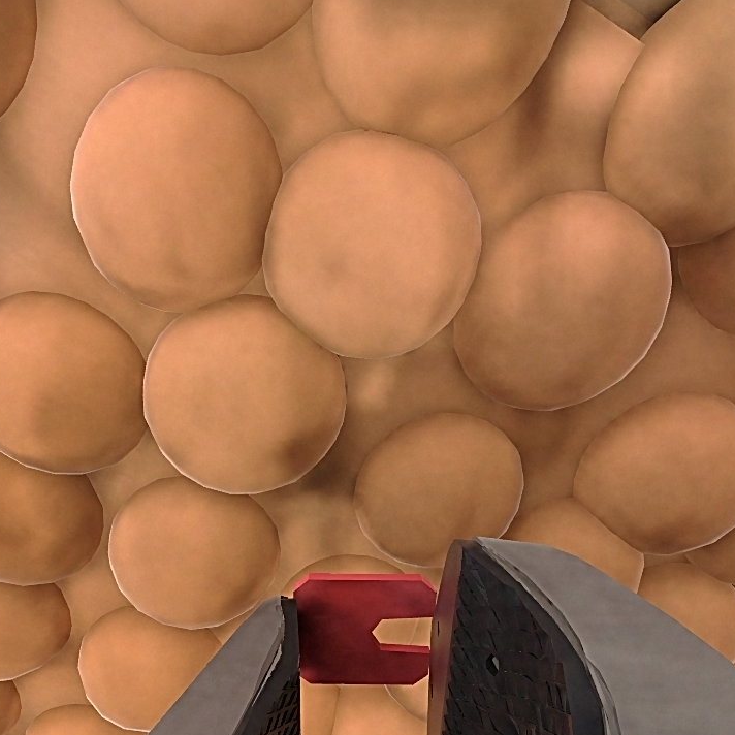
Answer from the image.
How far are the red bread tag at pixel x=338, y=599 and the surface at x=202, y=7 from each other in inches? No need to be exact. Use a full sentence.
Going straight from the red bread tag at pixel x=338, y=599 to the surface at x=202, y=7 covers 4 inches.

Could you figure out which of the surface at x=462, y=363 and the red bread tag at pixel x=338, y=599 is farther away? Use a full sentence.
As for the surface at x=462, y=363 and the red bread tag at pixel x=338, y=599, the farther away is the surface at x=462, y=363.

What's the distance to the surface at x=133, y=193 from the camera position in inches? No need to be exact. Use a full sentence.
The camera depth at the surface at x=133, y=193 is 4 inches.

